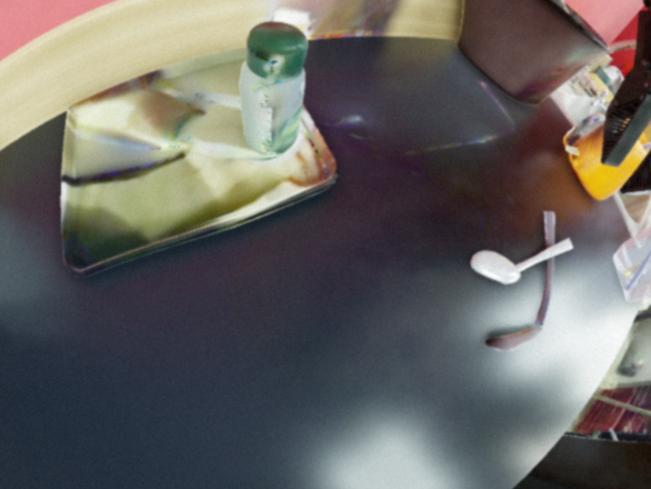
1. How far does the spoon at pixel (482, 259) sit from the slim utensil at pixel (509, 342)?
2.5 inches
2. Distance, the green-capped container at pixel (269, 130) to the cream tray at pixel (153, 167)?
3.4 inches
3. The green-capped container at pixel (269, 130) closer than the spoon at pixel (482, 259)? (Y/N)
Y
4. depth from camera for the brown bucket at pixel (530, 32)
8.0 inches
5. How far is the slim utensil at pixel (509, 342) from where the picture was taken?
6.5 inches
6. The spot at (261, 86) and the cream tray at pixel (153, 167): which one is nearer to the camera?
the spot at (261, 86)
